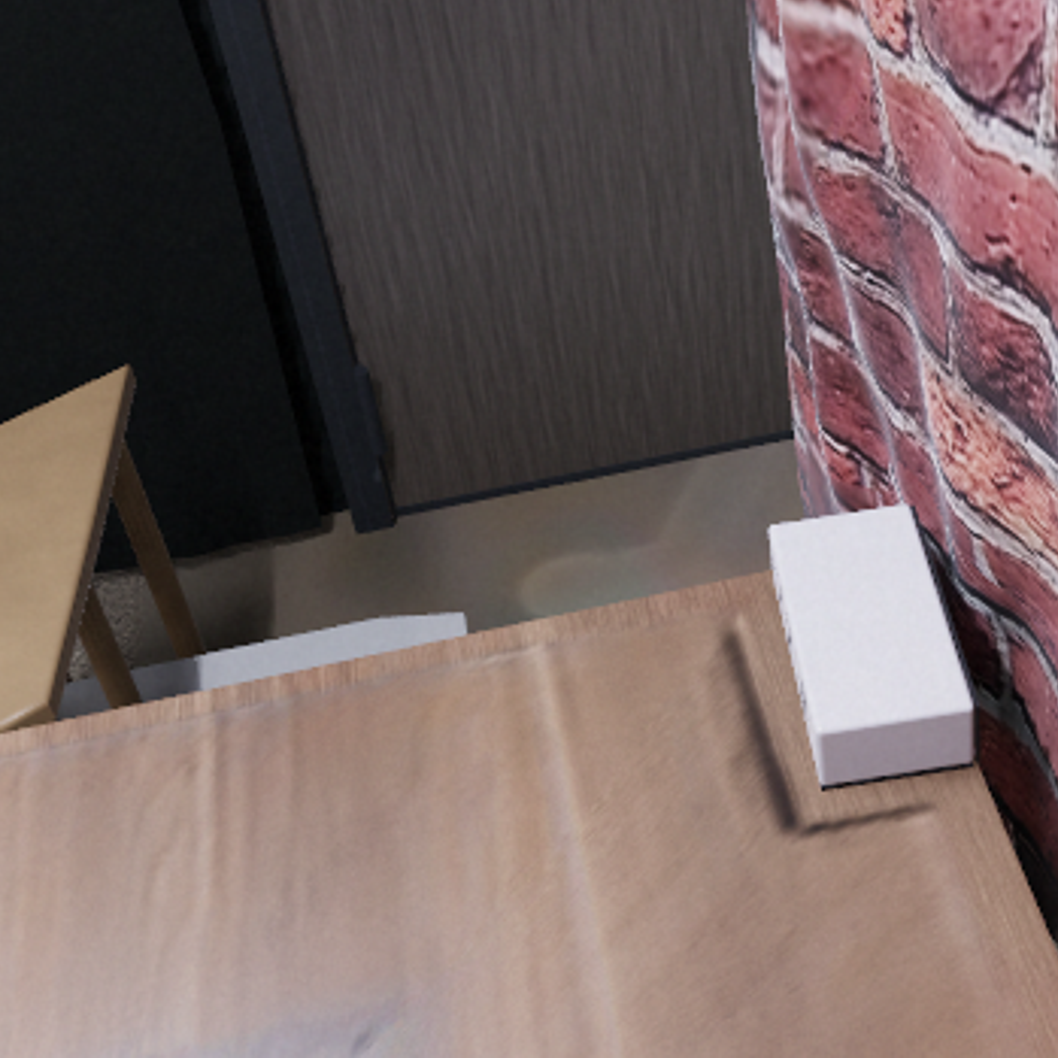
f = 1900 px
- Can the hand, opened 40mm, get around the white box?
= no
